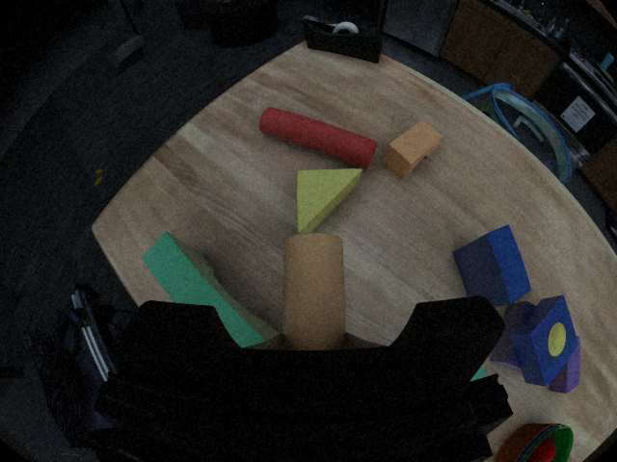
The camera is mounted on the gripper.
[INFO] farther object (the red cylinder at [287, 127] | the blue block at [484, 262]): The red cylinder
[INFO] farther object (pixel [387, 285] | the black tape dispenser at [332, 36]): The black tape dispenser at [332, 36]
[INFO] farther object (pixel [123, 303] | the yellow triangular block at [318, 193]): Pixel [123, 303]
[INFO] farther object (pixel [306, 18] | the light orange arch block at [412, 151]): Pixel [306, 18]
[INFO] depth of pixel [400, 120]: 349 mm
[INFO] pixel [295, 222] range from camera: 298 mm
